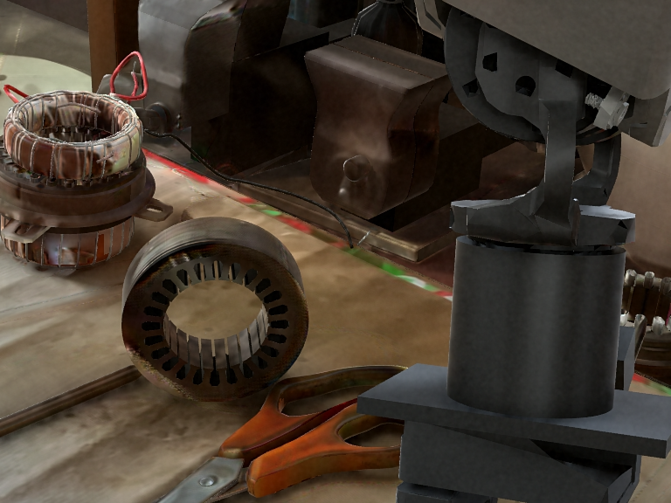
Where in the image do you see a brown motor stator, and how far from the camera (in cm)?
(166, 274), 68.1 cm

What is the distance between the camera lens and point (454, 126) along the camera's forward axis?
110.9 centimetres

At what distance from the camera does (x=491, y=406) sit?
440mm

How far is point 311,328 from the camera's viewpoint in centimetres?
79.4

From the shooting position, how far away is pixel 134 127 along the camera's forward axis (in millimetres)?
826

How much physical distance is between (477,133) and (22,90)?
0.835m

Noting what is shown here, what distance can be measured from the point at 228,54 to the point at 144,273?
446mm

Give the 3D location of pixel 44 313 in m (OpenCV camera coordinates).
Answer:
(-0.171, 0.037, 0.789)

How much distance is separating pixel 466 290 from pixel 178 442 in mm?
286

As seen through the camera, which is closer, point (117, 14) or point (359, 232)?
point (359, 232)

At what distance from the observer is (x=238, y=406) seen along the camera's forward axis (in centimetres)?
72.0

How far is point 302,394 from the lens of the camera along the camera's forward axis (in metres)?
0.724

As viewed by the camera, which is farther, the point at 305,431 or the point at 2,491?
the point at 305,431

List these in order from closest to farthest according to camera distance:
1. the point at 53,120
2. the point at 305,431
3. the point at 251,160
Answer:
1. the point at 305,431
2. the point at 53,120
3. the point at 251,160

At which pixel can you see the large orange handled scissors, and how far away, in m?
(268, 446), 0.674 m

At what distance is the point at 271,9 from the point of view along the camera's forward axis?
110.1cm

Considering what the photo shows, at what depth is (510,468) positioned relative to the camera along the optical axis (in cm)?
43.8

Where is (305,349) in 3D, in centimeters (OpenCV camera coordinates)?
(-1.7, 5.6, 77.3)

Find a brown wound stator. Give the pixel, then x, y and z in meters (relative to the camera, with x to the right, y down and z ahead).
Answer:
(80,144), at (-0.151, -0.064, 0.800)

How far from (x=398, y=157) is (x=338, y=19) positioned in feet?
1.207

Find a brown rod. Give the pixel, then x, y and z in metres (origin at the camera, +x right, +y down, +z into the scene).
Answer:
(53, 408), at (-0.146, 0.081, 0.698)
